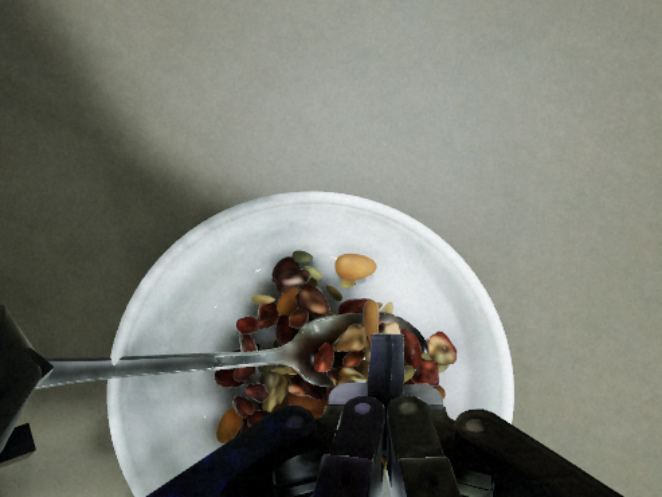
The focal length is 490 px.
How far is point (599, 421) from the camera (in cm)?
28.0
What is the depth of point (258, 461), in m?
0.120
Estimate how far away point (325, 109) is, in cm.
25.8
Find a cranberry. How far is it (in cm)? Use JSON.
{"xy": [267, 316], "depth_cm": 23.8}
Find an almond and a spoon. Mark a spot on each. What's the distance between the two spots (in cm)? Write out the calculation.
Almond: at (368, 266), depth ≈ 23.1 cm
Spoon: at (290, 352), depth ≈ 22.3 cm
Difference across the image ≈ 5.3 cm
Depth difference = 23.1 − 22.3 = 0.8 cm
Straight-line distance = √(difference across the image² + depth difference²) = √(5.3² + 0.8²) = 5.4 cm
